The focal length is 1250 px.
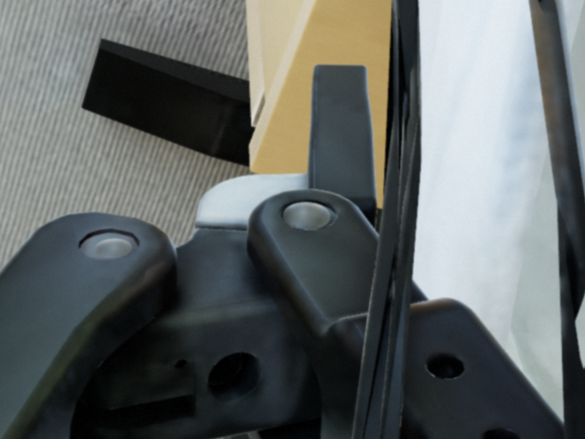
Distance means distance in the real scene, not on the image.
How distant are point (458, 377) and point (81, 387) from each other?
0.032 m

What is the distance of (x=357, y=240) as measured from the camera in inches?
4.60

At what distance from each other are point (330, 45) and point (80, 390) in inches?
15.46

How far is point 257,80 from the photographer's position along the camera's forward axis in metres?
0.571

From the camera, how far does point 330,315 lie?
0.349 ft

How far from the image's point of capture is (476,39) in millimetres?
189

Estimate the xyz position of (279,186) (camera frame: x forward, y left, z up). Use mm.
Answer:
(136, 1, 4)

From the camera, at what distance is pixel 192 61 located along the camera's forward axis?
1.306 meters

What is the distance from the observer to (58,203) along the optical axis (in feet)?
4.550

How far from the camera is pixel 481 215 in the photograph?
0.178 m

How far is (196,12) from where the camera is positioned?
1278 millimetres

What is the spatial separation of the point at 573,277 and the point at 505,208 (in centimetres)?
10.5

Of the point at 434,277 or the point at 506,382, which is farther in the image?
the point at 434,277

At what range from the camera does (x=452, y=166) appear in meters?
0.197

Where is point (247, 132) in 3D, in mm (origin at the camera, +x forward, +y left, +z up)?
(1214, 44, 84)

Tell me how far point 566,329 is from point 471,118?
117 millimetres

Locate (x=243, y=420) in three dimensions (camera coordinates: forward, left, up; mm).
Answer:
(124, 5, -20)

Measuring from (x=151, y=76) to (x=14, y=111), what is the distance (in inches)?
8.09
